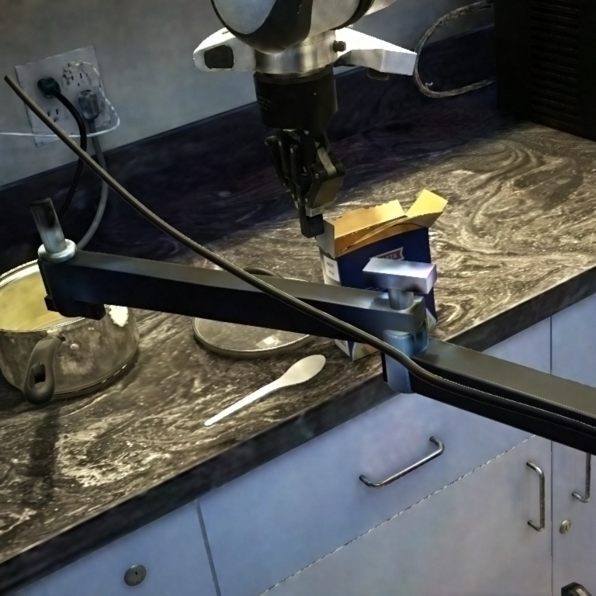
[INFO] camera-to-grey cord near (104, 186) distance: 4.6 ft
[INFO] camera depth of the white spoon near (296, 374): 3.5 ft
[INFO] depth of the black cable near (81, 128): 4.3 ft
